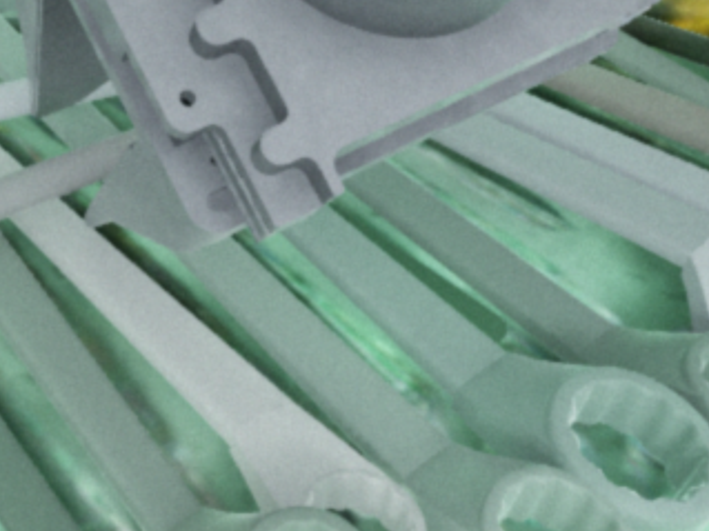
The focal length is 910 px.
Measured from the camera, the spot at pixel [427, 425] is 0.193 metres away.
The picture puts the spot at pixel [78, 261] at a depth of 0.207 metres.
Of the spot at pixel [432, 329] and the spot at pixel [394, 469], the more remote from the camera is the spot at pixel [432, 329].
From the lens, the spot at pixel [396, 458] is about 0.185 metres away.
